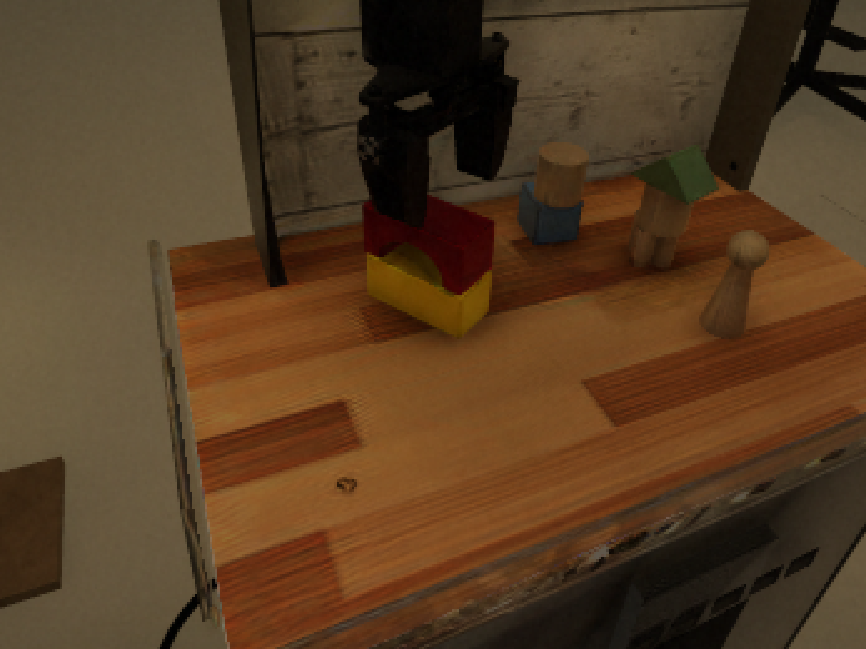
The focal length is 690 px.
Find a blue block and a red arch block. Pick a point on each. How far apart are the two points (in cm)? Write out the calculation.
Blue block: pixel (530, 213), depth ≈ 41.9 cm
Red arch block: pixel (472, 248), depth ≈ 32.6 cm
Difference across the image ≈ 4.0 cm
Depth difference = 41.9 − 32.6 = 9.3 cm
Distance = √(difference across the image² + depth difference²) = √(4.0² + 9.3²) = 10.1 cm
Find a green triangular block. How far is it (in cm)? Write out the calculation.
Position in the image: (685, 180)
Edge pixels: (665, 157), (686, 204)
Size in pixels = √((686 − 665)² + (204 − 157)²) = 51 px
Physical size ≈ 2.7 cm
Distance = focal length × physical size / size in pixels = 690 × 2.7 / 51 = 36.5 cm
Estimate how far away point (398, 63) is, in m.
0.294
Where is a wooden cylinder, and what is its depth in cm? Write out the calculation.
Position in the image: (565, 175)
Edge pixels: (557, 206), (565, 142)
Size in pixels = √((565 − 557)² + (206 − 142)²) = 64 px
Physical size ≈ 3.8 cm
Distance = focal length × physical size / size in pixels = 690 × 3.8 / 64 = 41.0 cm
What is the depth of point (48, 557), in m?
0.775
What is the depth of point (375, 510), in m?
0.267
